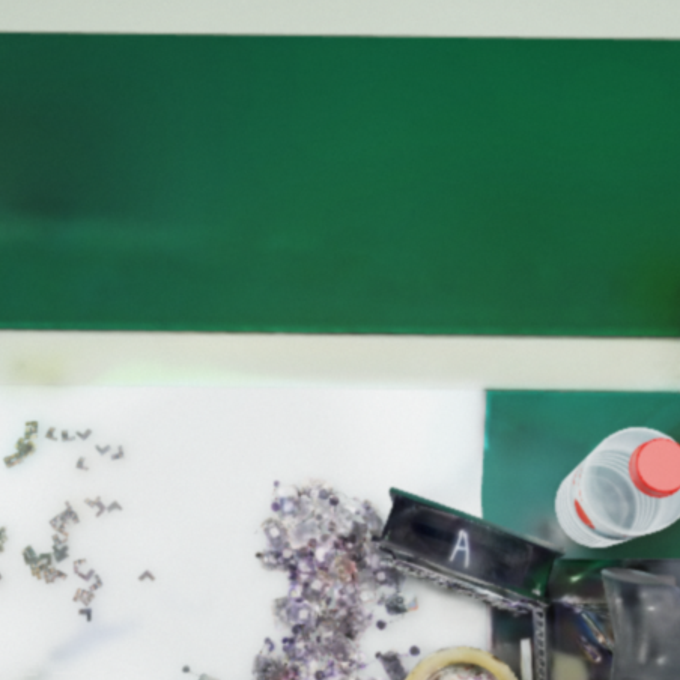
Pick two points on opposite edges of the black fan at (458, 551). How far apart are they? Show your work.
Real size ≈ 11.2 cm
Edges: (385, 526), (547, 583)
Size in the image = √((547 − 385)² + (583 − 526)²) = 172 px
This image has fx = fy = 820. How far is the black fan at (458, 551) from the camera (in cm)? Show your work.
Depth = focal length × real size / size in the image = 820 × 11.2 / 172 = 53.4 cm
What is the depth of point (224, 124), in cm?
76.4
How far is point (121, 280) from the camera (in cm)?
71.8
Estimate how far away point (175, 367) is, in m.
0.690
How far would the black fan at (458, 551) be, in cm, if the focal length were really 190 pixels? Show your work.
Depth = focal length × real size / size in the image = 190 × 11.2 / 172 = 12.4 cm
